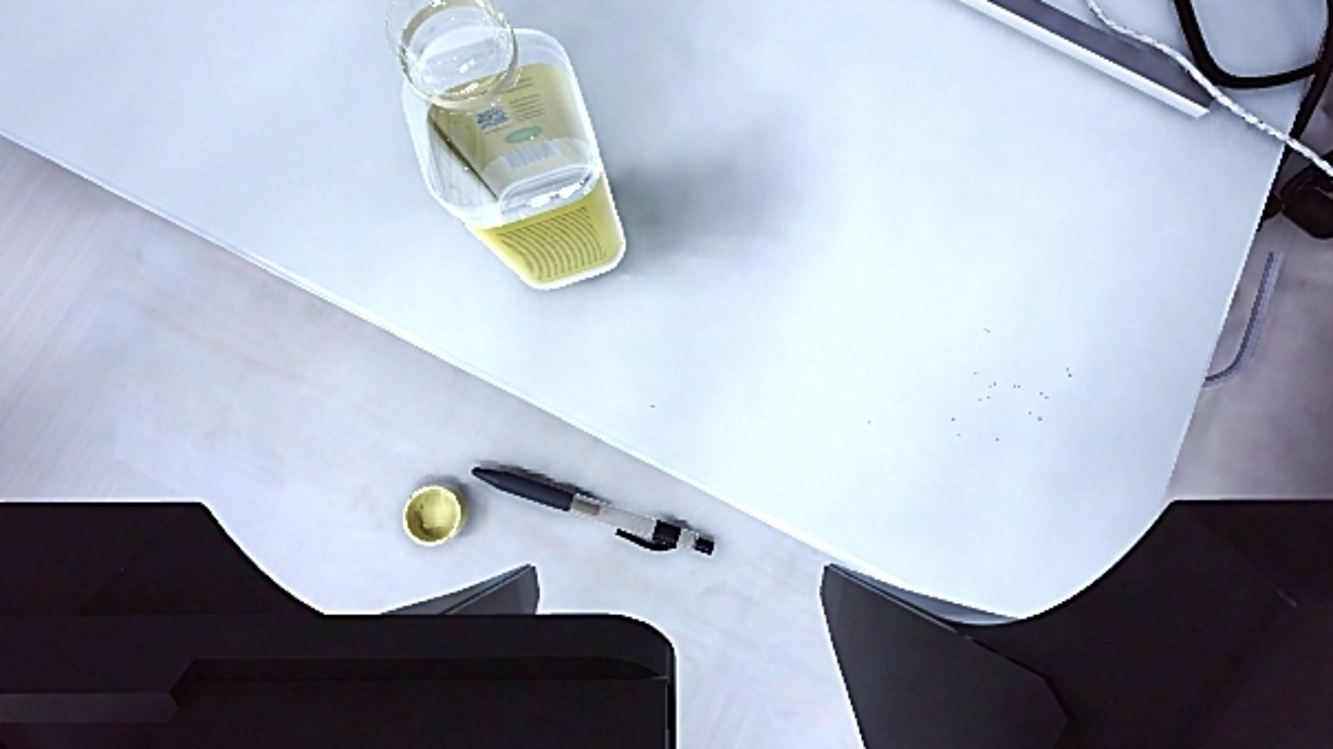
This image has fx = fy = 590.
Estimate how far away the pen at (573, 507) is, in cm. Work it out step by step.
Physical span ≈ 13.9 cm
Edge pixels: (474, 474), (711, 553)
Span in the image = √((711 - 474)² + (553 - 474)²) = 250 px
Distance from the camera = focal length · physical span / span in the image = 590 · 13.9 / 250 = 32.8 cm
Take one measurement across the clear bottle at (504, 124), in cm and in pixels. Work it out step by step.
Physical span ≈ 5.3 cm
Edge pixels: (416, 151), (583, 101)
Span in the image = √((583 - 416)² + (151 - 101)²) = 174 px
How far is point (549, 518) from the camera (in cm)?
33.4
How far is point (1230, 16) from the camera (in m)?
0.330
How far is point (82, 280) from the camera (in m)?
0.353
